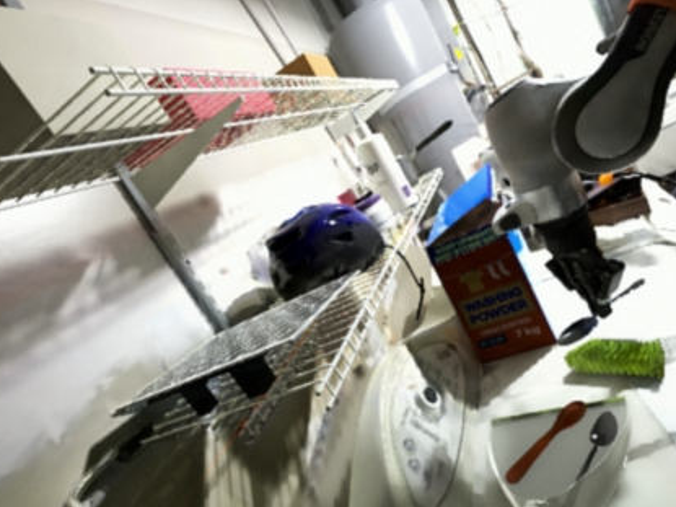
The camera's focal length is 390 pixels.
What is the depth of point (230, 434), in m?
0.66
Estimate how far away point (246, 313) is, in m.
0.79
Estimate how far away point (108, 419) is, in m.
0.51
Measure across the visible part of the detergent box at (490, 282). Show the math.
Real size ≈ 38.8 cm
Edges: (452, 194), (522, 353)
Size in the image = √((522 − 452)² + (353 − 194)²) = 174 px
